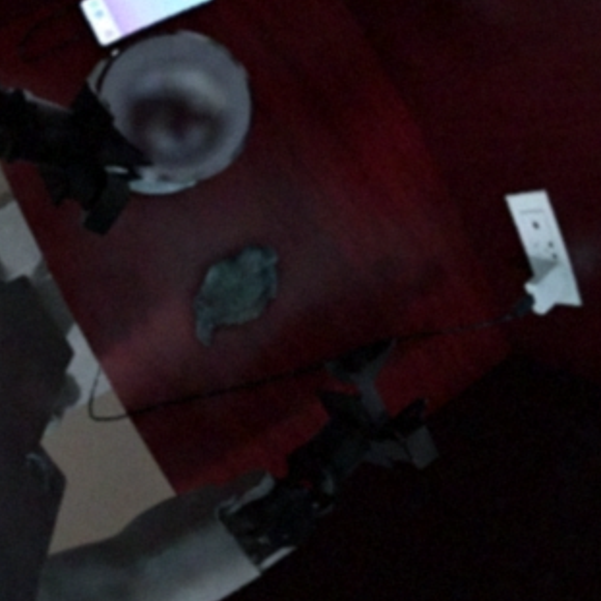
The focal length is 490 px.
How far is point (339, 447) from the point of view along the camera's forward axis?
1.565ft

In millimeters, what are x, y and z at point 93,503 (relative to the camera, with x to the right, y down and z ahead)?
(-624, 670, 1386)

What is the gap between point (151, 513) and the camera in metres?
0.459

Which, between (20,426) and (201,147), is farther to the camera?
(201,147)

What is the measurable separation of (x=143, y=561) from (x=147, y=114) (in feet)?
1.531

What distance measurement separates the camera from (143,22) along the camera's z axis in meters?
0.528

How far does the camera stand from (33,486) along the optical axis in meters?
0.283

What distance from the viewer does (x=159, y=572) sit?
39.8 cm

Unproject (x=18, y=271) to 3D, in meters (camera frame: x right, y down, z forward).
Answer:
(-0.634, -0.055, 0.981)

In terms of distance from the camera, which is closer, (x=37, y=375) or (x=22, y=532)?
(x=22, y=532)

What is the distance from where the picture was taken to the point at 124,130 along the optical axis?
1.616 ft

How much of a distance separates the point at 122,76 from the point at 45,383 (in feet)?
1.279

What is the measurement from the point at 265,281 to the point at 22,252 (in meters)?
0.677

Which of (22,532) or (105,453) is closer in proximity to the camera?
(22,532)

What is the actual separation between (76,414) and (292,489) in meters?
1.111

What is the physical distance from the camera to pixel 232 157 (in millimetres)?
493

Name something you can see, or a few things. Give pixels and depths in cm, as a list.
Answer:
- white wall socket (549, 242): 56.1 cm
- cloth (232, 302): 61.6 cm

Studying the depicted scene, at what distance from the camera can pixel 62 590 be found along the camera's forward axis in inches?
15.47
